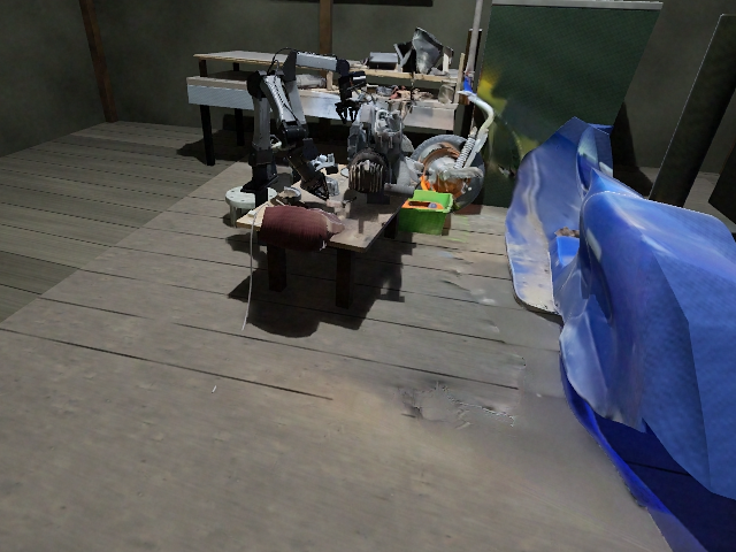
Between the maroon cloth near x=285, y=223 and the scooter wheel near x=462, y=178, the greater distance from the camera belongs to the scooter wheel.
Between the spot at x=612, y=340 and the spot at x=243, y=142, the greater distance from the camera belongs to the spot at x=243, y=142.
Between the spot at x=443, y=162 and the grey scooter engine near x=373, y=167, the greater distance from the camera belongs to the spot at x=443, y=162.
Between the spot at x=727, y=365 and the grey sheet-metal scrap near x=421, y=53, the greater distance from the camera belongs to the grey sheet-metal scrap near x=421, y=53.
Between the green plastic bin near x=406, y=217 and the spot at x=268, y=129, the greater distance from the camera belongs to the green plastic bin near x=406, y=217.
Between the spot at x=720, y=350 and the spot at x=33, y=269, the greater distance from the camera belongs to the spot at x=33, y=269.
